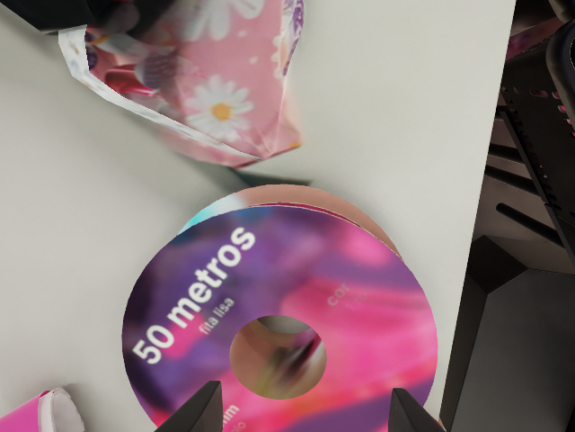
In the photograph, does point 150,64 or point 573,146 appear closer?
point 150,64

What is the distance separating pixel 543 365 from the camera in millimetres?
798

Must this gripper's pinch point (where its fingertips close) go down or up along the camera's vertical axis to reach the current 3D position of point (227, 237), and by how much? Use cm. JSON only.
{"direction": "up", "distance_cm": 4.0}

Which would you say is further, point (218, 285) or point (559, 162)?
point (559, 162)

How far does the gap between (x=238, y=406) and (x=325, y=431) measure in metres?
0.033

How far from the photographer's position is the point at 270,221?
0.130 meters

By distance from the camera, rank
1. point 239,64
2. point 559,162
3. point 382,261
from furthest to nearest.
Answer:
point 559,162 → point 239,64 → point 382,261

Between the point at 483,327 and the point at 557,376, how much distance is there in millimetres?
188

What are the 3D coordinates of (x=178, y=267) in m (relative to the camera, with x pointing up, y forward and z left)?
(-0.017, 0.137, 0.036)

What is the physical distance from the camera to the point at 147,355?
0.482 ft

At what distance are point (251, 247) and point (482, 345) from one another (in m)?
0.806

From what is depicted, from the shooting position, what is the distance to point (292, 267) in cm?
13.4

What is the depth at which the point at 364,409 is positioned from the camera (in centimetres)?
14.8

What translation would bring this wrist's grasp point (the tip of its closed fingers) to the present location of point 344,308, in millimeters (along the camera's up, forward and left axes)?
(16, 35, -14)

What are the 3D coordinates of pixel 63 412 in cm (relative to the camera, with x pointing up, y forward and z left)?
(-9.9, 21.2, 11.3)

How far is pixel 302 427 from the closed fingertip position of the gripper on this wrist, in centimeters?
5.9

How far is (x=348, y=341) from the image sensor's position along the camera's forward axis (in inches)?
5.54

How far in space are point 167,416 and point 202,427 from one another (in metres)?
0.081

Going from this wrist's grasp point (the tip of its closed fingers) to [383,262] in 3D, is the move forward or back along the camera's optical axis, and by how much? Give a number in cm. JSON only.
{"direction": "forward", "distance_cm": 3.0}

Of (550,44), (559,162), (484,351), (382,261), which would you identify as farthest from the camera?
(484,351)

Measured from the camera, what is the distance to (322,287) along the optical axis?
13.6 centimetres

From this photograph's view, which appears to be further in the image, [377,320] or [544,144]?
[544,144]

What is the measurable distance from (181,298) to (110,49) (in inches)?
3.92

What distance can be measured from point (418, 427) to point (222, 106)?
13.3cm

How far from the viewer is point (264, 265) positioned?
0.442ft

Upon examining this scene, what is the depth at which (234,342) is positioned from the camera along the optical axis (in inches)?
6.04

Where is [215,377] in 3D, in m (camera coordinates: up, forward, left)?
(-0.057, 0.148, 0.026)
